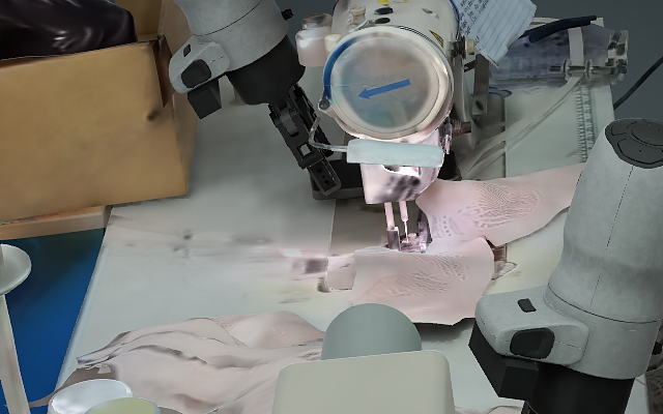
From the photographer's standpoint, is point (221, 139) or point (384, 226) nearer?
point (384, 226)

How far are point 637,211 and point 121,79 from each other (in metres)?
0.972

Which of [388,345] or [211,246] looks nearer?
[388,345]

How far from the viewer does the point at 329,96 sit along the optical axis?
2.467 m

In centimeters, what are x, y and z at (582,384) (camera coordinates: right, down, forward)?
(18.4, 13.0, 192.1)

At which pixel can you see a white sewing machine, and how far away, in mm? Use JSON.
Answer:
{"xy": [384, 104], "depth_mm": 2460}

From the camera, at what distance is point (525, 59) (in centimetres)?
299.6

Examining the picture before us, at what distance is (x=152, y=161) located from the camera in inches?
109.07

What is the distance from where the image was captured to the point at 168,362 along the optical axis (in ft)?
7.223

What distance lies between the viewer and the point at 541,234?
2.580 m

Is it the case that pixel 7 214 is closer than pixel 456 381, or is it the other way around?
pixel 456 381

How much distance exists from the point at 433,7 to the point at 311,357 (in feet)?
1.627

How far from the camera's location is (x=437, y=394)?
1.810 meters

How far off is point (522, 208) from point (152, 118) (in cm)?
41.4

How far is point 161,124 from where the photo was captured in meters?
2.754

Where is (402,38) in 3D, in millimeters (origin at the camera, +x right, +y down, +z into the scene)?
(66, -156, 2437)

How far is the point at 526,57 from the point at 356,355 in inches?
45.57

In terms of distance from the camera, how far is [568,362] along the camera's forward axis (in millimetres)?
1908
